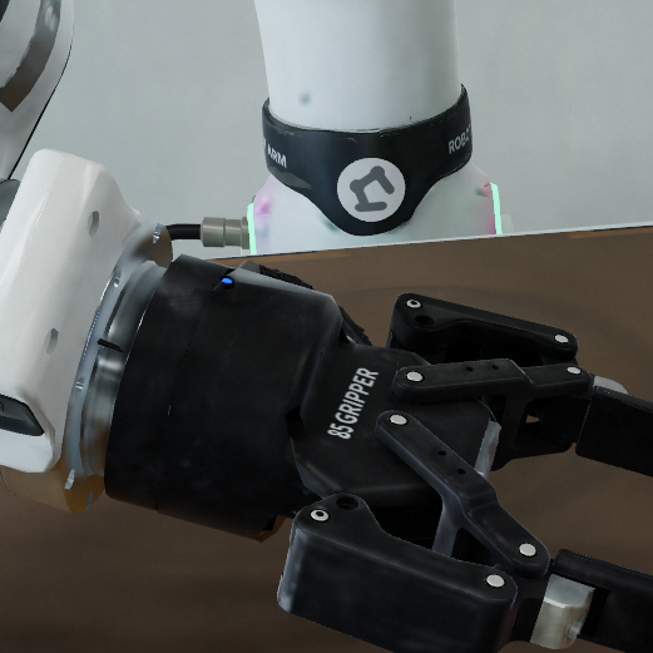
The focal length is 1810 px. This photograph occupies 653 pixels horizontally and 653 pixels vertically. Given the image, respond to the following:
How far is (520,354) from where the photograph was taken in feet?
1.890

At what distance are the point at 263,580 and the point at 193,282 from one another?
0.597 ft

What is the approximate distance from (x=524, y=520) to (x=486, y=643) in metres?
0.226

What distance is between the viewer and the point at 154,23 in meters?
1.499

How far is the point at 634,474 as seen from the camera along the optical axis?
0.696 m

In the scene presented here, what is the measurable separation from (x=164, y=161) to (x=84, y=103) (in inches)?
3.24

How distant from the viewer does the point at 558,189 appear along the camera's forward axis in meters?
1.555

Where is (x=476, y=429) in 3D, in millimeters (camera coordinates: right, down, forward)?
(43, 29, 516)

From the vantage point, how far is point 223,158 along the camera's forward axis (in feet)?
5.082

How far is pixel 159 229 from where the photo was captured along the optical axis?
52.7 cm

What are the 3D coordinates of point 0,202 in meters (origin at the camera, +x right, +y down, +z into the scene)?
(-0.091, -0.035, 0.511)

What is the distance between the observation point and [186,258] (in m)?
0.518

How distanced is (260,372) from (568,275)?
40.4cm

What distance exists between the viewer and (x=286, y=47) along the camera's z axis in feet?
3.239

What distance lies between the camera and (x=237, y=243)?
1.164 metres

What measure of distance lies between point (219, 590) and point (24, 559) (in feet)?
0.268

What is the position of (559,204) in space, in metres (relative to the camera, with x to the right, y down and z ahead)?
(0.201, -0.105, 1.561)
